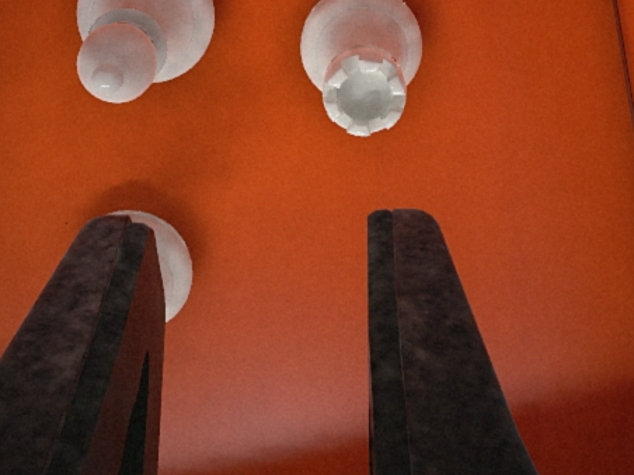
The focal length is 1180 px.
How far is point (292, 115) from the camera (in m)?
0.183
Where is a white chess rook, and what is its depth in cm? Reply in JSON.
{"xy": [361, 66], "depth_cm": 15.1}
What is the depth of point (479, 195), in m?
0.187
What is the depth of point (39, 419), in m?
0.081
